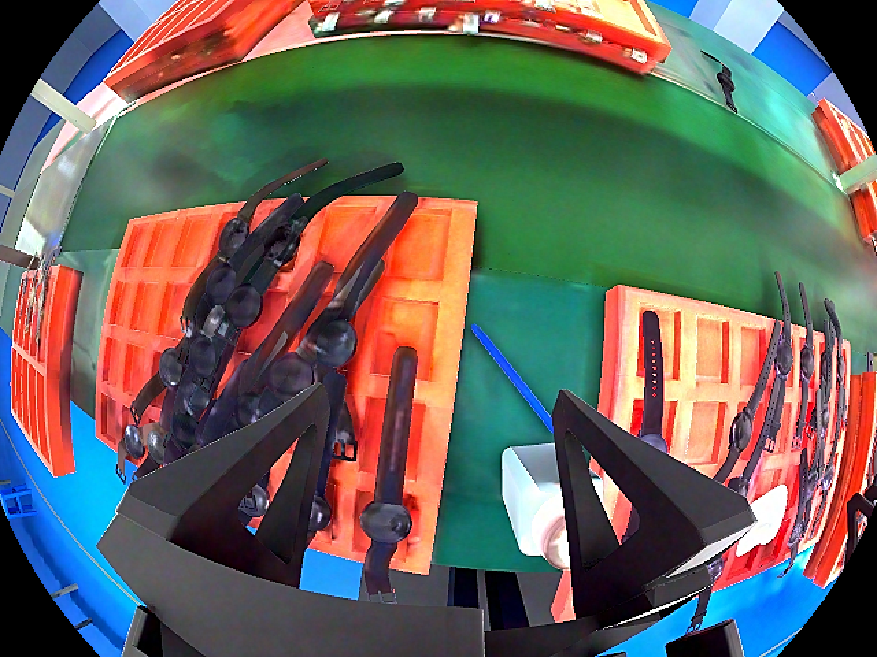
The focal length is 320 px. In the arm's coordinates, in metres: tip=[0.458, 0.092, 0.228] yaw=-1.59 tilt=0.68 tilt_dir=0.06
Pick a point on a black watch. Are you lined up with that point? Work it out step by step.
Black watch: pixel (380, 526)
Spot straight below the gripper: (451, 383)
Error right in the picture: about -0.056 m
Error up in the picture: about -0.125 m
Picture right, in the arm's axes = (cos(yaw), sin(yaw)) = (cos(-1.59), sin(-1.59)) = (-0.019, -1.000)
Picture up, in the arm's axes = (-sin(yaw), cos(yaw)) = (1.000, -0.019)
Move = error right * picture right + error up * picture up = -0.056 * (-0.019, -1.000) + (-0.125) * (1.000, -0.019) = (-0.124, 0.058) m
New position = tip + move = (0.458, 0.092) + (-0.124, 0.058) = (0.334, 0.150) m
Length of the move = sqrt((-0.124)^2 + 0.058^2) = 0.137 m
Lined up (within 0.02 m)? 0.137 >= 0.02, so no
